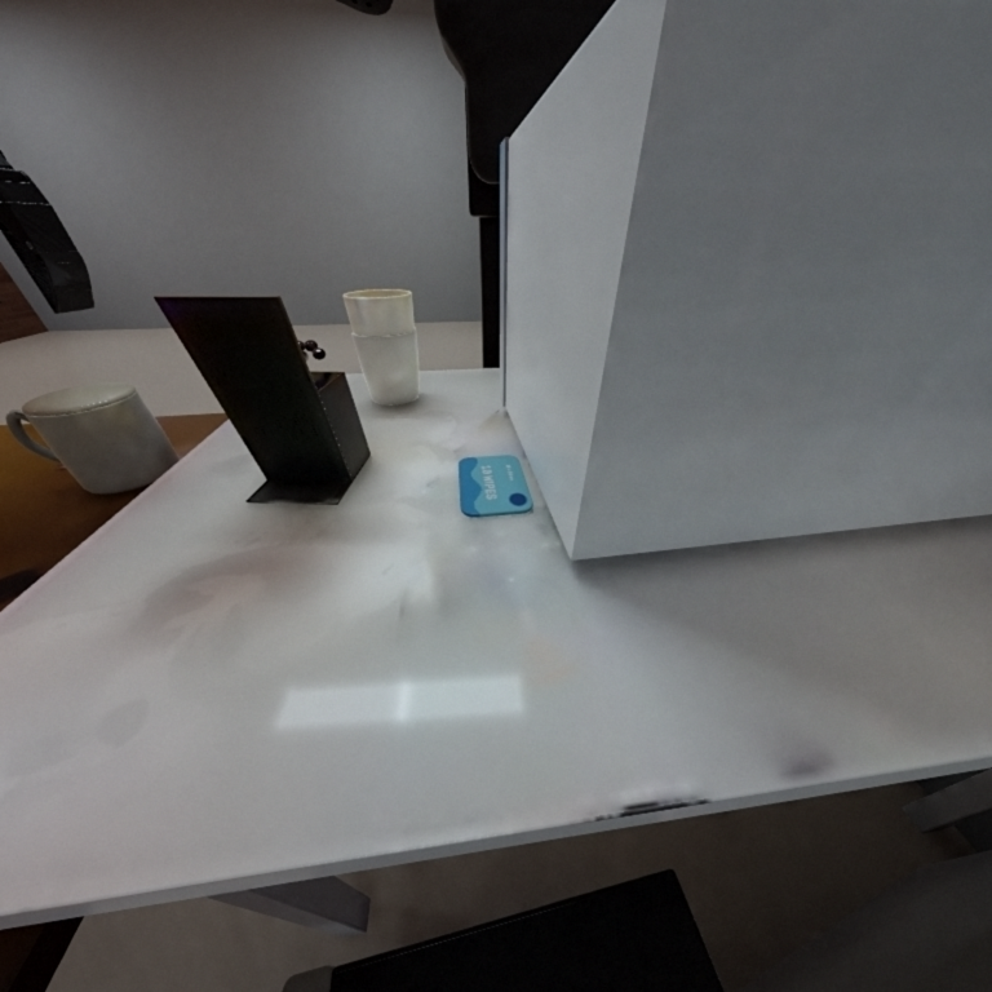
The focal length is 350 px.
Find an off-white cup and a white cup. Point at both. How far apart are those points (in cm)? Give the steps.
Off-white cup: pixel (388, 315), depth ≈ 41.9 cm
White cup: pixel (388, 357), depth ≈ 44.4 cm
Gap across the image ≈ 4.0 cm
Depth gap = 44.4 - 41.9 = 2.5 cm
Distance = sqrt(gap across the image^2 + depth gap^2) = sqrt(4.0^2 + 2.5^2) = 4.7 cm
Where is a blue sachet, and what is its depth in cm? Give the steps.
Location: (479, 474)
Opposite edges: (459, 488), (526, 483)
Span in pixels = sqrt((526 - 459)^2 + (488 - 483)^2) = 67 px
True span ≈ 6.2 cm
Distance = focal length * true span / span in pixels = 350 * 6.2 / 67 = 32.4 cm
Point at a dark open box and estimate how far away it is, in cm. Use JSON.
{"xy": [222, 340], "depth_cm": 24.4}
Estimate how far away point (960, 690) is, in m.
0.181
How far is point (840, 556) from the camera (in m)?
0.257
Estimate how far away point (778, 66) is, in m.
0.112
